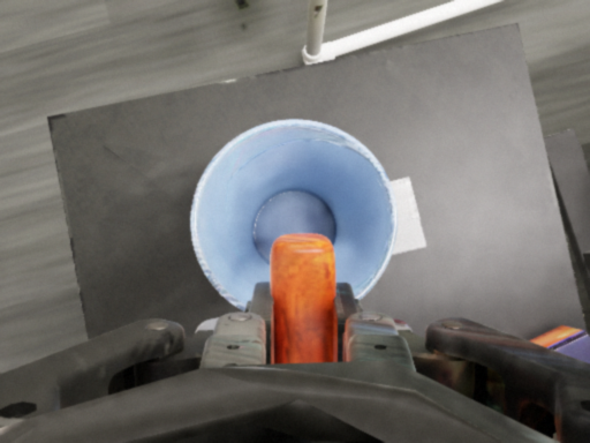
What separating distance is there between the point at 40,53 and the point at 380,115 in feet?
3.92

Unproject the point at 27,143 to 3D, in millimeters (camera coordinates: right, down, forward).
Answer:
(-584, -169, 1388)

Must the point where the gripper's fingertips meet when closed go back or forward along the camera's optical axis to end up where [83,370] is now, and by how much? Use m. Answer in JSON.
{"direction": "back", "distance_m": 0.074}

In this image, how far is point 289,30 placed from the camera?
141.0 centimetres

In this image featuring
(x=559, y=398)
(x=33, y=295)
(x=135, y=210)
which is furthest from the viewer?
(x=33, y=295)

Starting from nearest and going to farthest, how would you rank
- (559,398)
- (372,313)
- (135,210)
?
(559,398) → (372,313) → (135,210)

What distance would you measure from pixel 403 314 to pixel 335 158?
0.14 metres

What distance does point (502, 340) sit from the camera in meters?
0.14

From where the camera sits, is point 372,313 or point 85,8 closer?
point 372,313

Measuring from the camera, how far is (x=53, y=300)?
1.37m

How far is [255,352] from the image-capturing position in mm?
120

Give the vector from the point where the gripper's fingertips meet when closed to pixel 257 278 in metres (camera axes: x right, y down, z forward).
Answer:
(-0.023, 0.002, 0.148)

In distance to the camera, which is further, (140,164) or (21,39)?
(21,39)

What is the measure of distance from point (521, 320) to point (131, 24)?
1.22m

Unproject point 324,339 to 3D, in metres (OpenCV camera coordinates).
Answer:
(0.008, 0.033, 0.176)

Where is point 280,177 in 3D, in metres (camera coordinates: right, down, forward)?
(-0.008, -0.026, 0.374)

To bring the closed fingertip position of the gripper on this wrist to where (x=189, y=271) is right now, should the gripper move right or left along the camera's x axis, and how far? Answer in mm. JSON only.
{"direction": "left", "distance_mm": 71}

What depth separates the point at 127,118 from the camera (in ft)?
1.37

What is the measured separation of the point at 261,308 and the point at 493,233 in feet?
0.94

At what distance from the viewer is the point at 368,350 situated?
121mm

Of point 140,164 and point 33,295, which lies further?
point 33,295

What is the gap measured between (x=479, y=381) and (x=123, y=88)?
1357 millimetres

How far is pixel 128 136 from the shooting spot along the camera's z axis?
417 mm

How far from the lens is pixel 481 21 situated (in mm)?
1417

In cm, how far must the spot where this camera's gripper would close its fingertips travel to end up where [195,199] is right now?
10.2

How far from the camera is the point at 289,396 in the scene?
0.157 feet

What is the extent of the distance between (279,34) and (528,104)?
1060 mm
